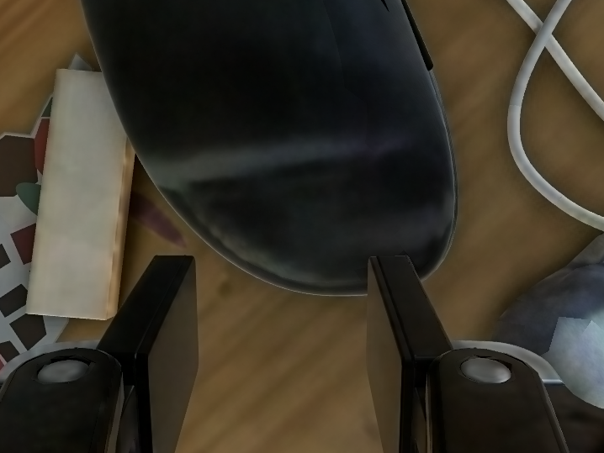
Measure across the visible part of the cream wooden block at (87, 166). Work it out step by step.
True span ≈ 7.5 cm
Edge pixels: (70, 317), (98, 72)
Apparent span = √((98 − 70)² + (317 − 72)²) = 247 px
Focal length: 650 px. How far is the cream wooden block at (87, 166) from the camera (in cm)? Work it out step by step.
Distance from the camera = focal length × true span / apparent span = 650 × 7.5 / 247 = 19.7 cm
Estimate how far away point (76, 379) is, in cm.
6.6
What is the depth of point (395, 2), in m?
0.166
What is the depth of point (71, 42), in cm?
22.1
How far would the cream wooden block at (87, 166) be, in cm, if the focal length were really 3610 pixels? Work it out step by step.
Distance from the camera = focal length × true span / apparent span = 3610 × 7.5 / 247 = 109.6 cm
